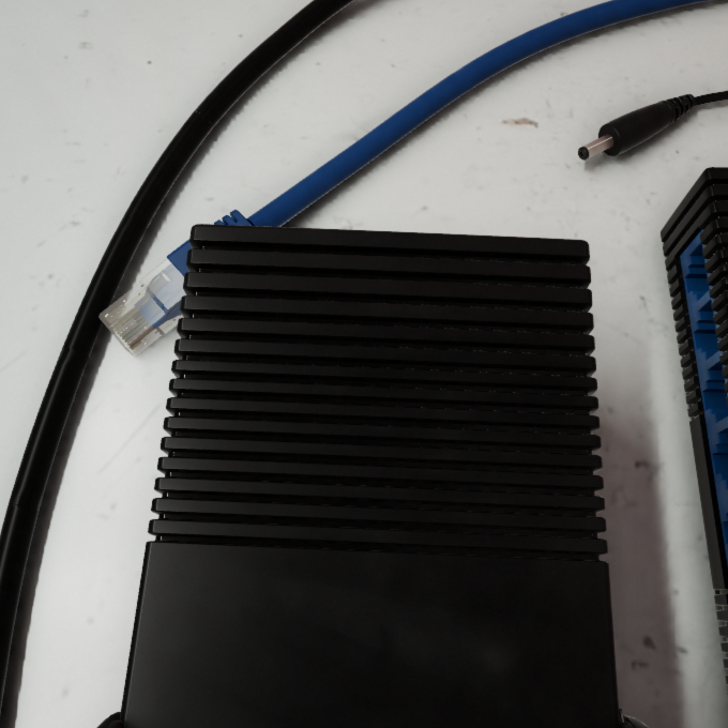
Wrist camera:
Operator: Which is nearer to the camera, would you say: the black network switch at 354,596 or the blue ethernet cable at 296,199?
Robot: the black network switch
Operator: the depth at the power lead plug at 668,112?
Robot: 17.5 centimeters
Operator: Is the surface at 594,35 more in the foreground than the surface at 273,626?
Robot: no
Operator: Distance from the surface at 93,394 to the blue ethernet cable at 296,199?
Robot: 6.9 centimeters
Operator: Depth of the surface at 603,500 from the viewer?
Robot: 9.5 centimeters
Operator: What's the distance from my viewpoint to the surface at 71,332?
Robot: 15.7 centimeters
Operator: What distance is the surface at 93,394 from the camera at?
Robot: 15.8 centimeters
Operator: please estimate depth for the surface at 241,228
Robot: 10.9 centimeters
